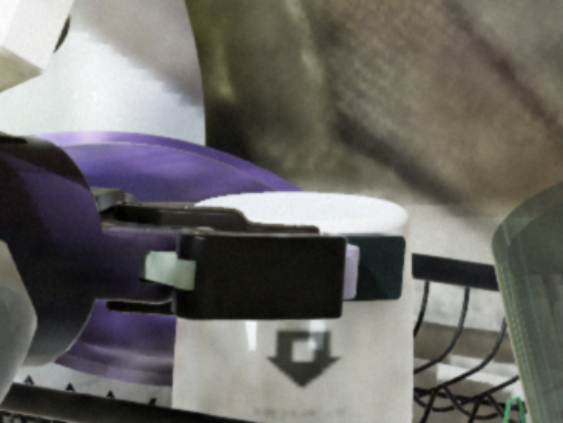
### Estimate how far from the lens point (x=474, y=275) is. Report lengths in centimetres. Say it as you would aloud.
One hundred forty-one centimetres

### Please estimate how far point (x=141, y=360) lies from point (x=0, y=309). Report lengths in centimetres. Say it as you would aloud.
Thirty-two centimetres

### When you look at this photo, can you tell me which of the two, point (x=330, y=227) or point (x=170, y=147), is positioned farther away from the camera that took it?
Point (x=170, y=147)

### Please report the distance between the lens and point (x=384, y=335). Report lengths in centimetres. Say it as you would aloud.
One hundred twenty-four centimetres

### What's the depth to point (x=293, y=328) in centimetres? Say it as you would aloud.
One hundred twenty-three centimetres

### Guess how far point (x=141, y=360) is from the lens. Report lengths in centimetres. Say it as you would aloud.
One hundred thirty centimetres

### Report the depth value at point (x=0, y=309). Report lengths in centimetres. Say it as you would aloud.
Ninety-seven centimetres

